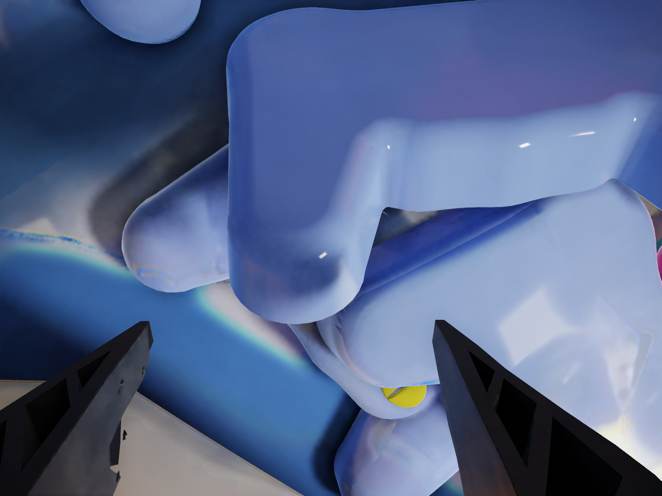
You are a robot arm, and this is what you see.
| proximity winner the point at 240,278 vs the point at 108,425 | the point at 108,425 |
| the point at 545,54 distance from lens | 5.6 in |
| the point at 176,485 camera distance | 5.0 in |
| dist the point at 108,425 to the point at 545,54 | 4.7 in |
